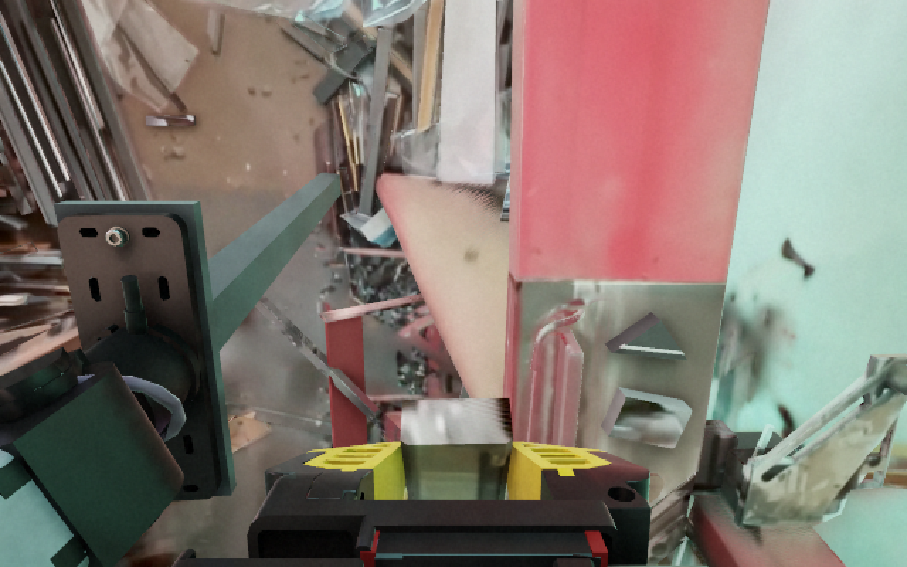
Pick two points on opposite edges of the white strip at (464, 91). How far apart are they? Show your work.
Physical span ≈ 10.0 cm
Edge pixels: (440, 91), (494, 91)
Span in pixels = 494 - 440 = 54 px
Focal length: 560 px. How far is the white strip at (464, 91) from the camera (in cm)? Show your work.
Depth = focal length · physical span / span in pixels = 560 · 10.0 / 54 = 103.7 cm
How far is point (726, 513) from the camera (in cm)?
43.7
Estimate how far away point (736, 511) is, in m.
0.423
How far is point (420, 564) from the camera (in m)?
0.099
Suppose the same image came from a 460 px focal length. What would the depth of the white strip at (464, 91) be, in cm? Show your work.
Depth = focal length · physical span / span in pixels = 460 · 10.0 / 54 = 85.2 cm
